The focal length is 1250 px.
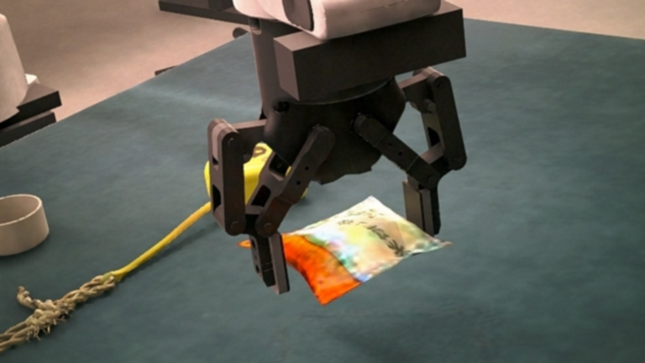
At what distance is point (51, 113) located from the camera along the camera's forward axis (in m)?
1.26

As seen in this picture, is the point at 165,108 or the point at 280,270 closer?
the point at 280,270

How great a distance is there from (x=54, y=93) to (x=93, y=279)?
0.41 meters

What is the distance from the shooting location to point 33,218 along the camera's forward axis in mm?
968

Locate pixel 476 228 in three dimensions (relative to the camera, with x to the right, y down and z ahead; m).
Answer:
(0.111, 0.034, 0.900)

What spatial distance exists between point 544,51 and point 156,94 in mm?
386

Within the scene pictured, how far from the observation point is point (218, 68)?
130.4cm

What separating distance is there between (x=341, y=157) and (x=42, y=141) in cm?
56.7

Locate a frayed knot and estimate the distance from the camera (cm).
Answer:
[86,292], 88.3 cm

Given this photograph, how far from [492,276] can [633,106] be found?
0.30m

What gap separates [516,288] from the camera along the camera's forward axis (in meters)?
0.82

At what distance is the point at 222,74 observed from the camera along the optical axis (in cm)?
128.6

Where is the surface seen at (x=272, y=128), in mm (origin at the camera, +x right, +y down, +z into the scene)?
(-27, -28, 668)

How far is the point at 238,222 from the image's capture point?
676 millimetres

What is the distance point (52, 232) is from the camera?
1.00 m

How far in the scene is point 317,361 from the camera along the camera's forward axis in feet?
2.53

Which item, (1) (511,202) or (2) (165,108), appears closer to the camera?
(1) (511,202)

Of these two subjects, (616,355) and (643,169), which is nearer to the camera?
(616,355)
